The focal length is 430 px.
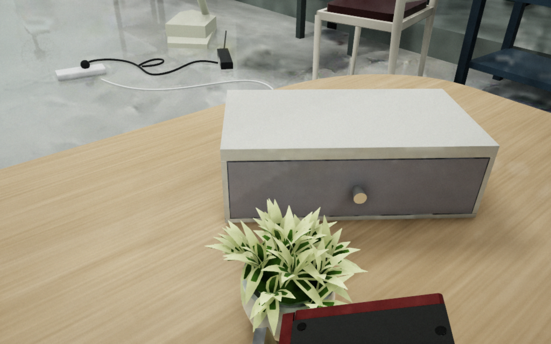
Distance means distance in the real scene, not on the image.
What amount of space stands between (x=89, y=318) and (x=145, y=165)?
0.21 m

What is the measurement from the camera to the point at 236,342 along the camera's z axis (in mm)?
299

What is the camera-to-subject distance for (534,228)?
408 mm

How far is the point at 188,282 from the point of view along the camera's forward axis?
346 mm

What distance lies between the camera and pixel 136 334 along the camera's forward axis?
11.96 inches

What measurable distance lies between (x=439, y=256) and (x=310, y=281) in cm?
15.0

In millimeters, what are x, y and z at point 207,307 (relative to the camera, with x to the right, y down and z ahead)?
(-52, 103, 325)

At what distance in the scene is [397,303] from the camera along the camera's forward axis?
0.19 m

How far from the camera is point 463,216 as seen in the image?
1.377 ft

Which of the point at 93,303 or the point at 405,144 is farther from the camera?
the point at 405,144

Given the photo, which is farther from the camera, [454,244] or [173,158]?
[173,158]

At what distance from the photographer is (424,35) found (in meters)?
1.75

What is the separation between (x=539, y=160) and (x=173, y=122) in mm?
467

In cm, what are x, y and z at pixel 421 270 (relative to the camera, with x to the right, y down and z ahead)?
(12.2, 8.3, 36.0)

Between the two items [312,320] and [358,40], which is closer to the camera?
[312,320]

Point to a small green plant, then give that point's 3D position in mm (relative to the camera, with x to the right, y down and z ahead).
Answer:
(287, 268), at (8, 63, 279)

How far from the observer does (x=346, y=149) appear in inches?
14.64

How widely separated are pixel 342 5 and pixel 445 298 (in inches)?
56.27
